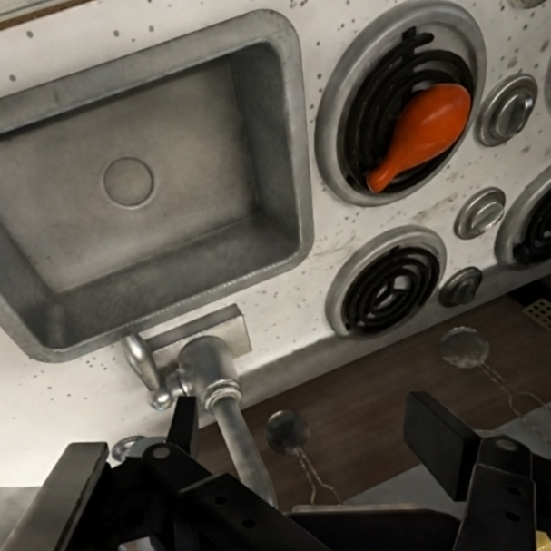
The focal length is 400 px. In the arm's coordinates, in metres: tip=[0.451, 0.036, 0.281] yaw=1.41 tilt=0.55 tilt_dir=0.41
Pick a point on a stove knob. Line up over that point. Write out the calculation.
Stove knob: at (507, 113)
Where the gripper would land: (163, 178)
Gap right in the picture ≈ 0.262 m
Gap up in the picture ≈ 0.041 m
Picture right, in the arm's axes = (cos(yaw), sin(yaw)) = (cos(1.41), sin(1.41)) = (0.160, 0.987)
Picture up, in the arm's axes = (-sin(yaw), cos(yaw)) = (-0.987, 0.160)
Move = gap right · picture right + gap up · picture up = 0.262 · (0.160, 0.987) + 0.041 · (-0.987, 0.160) = (0.001, 0.265) m
Target = tip + move = (0.451, 0.036) + (0.001, 0.265) = (0.452, 0.301) m
Distance to move = √(0.001² + 0.265²) = 0.265 m
Lined up before moving (within 0.02 m)? 0.265 ≥ 0.02, so no
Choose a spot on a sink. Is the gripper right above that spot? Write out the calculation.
Sink: at (189, 183)
Where the gripper would land: (163, 178)
Gap right in the picture ≈ 0.022 m
Gap up in the picture ≈ -0.008 m
Picture right, in the arm's axes = (cos(yaw), sin(yaw)) = (cos(1.41), sin(1.41)) = (0.160, 0.987)
Picture up, in the arm's axes = (-sin(yaw), cos(yaw)) = (-0.987, 0.160)
Move = gap right · picture right + gap up · picture up = 0.022 · (0.160, 0.987) + (-0.008) · (-0.987, 0.160) = (0.011, 0.020) m
Target = tip + move = (0.451, 0.036) + (0.011, 0.020) = (0.462, 0.056) m
Distance to move = √(0.011² + 0.020²) = 0.023 m
Lined up (within 0.02 m)? 0.023 ≥ 0.02, so no
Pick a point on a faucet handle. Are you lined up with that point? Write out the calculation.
Faucet handle: at (128, 340)
Where the gripper would land: (163, 178)
Gap right in the picture ≈ -0.060 m
Gap up in the picture ≈ -0.083 m
Picture right, in the arm's axes = (cos(yaw), sin(yaw)) = (cos(1.41), sin(1.41)) = (0.160, 0.987)
Picture up, in the arm's axes = (-sin(yaw), cos(yaw)) = (-0.987, 0.160)
Move = gap right · picture right + gap up · picture up = -0.060 · (0.160, 0.987) + (-0.083) · (-0.987, 0.160) = (0.072, -0.072) m
Target = tip + move = (0.451, 0.036) + (0.072, -0.072) = (0.523, -0.036) m
Distance to move = √(0.072² + (-0.072)²) = 0.102 m
Lined up (within 0.02 m)? 0.102 ≥ 0.02, so no
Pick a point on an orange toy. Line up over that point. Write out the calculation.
Orange toy: at (445, 109)
Where the gripper would land: (163, 178)
Gap right in the picture ≈ 0.165 m
Gap up in the picture ≈ 0.061 m
Picture right, in the arm's axes = (cos(yaw), sin(yaw)) = (cos(1.41), sin(1.41)) = (0.160, 0.987)
Picture up, in the arm's axes = (-sin(yaw), cos(yaw)) = (-0.987, 0.160)
Move = gap right · picture right + gap up · picture up = 0.165 · (0.160, 0.987) + 0.061 · (-0.987, 0.160) = (-0.034, 0.173) m
Target = tip + move = (0.451, 0.036) + (-0.034, 0.173) = (0.417, 0.209) m
Distance to move = √((-0.034)² + 0.173²) = 0.176 m
Lined up before moving (within 0.02 m)? 0.176 ≥ 0.02, so no
